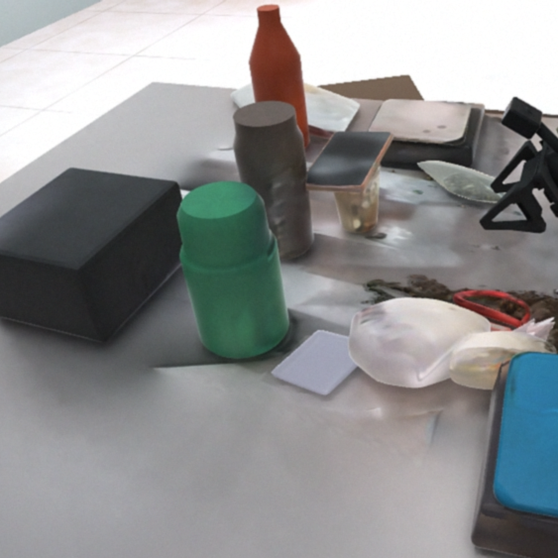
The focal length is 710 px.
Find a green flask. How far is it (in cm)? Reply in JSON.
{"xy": [252, 279], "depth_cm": 72.4}
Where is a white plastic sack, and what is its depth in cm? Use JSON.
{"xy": [409, 335], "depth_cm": 68.7}
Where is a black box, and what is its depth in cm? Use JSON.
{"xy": [50, 257], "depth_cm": 77.6}
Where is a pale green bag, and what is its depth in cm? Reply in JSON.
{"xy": [471, 180], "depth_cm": 99.9}
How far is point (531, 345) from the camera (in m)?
0.702
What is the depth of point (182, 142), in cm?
125.5
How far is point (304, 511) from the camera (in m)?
0.615
